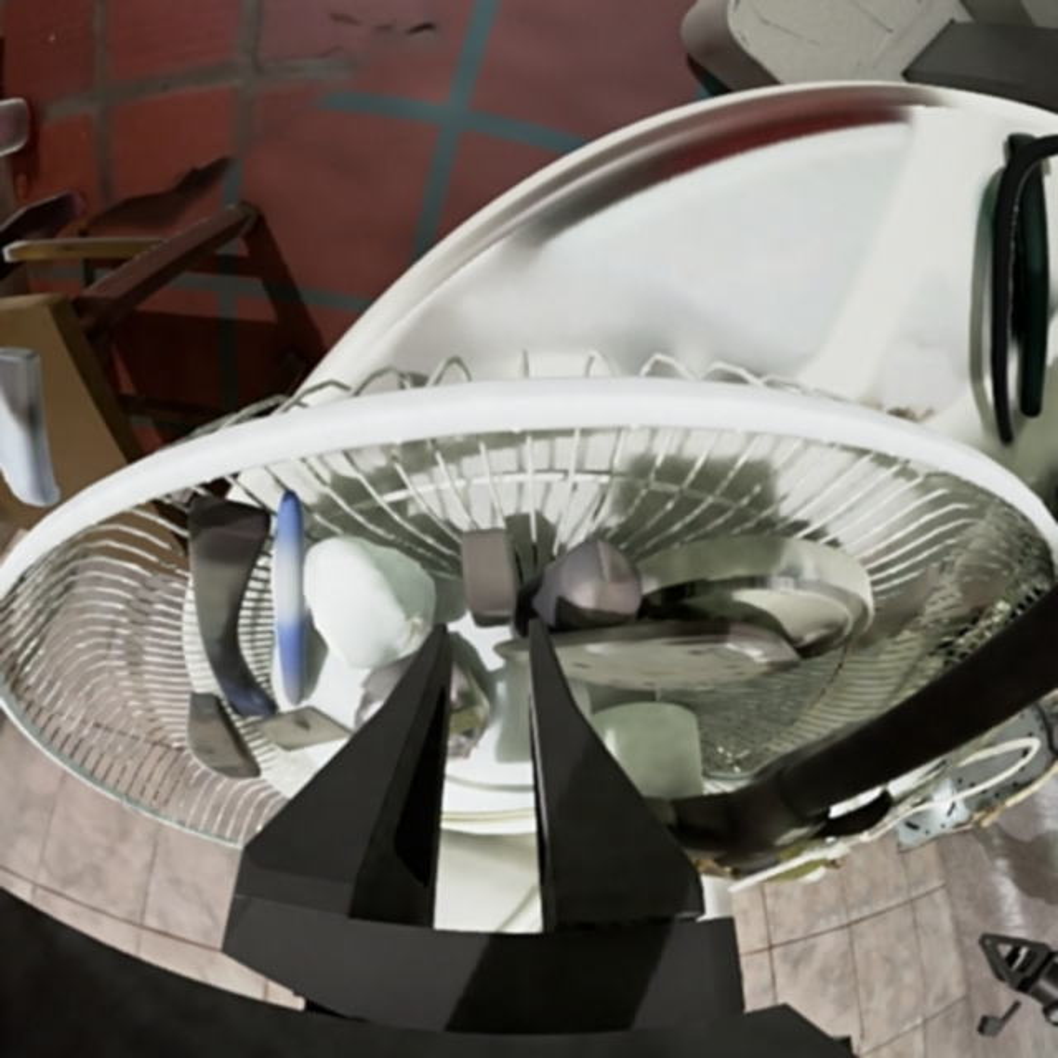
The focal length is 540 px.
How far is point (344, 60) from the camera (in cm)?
51.7
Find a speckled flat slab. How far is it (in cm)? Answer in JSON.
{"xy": [614, 660], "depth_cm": 16.4}
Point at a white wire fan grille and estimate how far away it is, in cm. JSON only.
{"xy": [551, 397], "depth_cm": 4.8}
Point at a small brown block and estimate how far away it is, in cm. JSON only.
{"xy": [483, 579], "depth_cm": 13.6}
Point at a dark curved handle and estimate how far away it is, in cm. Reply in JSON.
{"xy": [219, 526], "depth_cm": 10.7}
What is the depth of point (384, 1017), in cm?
4.7
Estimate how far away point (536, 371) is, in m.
0.14
